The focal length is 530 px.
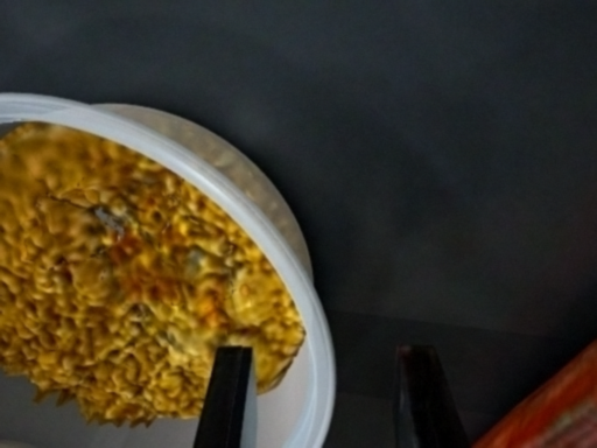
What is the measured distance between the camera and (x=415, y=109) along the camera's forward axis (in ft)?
0.40

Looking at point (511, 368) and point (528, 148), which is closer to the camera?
point (528, 148)

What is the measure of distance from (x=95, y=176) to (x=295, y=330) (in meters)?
0.07

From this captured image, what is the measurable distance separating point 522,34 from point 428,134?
28 millimetres

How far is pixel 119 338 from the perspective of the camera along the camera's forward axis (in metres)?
0.15

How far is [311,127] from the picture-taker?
127mm

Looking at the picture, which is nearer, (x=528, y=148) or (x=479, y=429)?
(x=528, y=148)

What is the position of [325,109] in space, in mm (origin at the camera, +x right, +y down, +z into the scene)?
(7, -27, 125)

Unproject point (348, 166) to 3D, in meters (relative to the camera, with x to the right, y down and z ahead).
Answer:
(0.012, -0.014, 0.130)

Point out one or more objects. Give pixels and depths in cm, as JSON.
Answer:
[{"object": "round plastic container", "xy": [265, 211], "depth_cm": 11.5}, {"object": "yellow food", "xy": [74, 308], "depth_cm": 14.8}]

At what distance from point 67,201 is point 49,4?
48mm

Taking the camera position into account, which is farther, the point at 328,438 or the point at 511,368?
the point at 328,438

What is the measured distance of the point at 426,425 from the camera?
81 mm

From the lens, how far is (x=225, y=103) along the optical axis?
0.13 metres

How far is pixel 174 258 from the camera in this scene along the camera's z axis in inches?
5.69

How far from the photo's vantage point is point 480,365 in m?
0.15

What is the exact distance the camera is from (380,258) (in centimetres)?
13.9
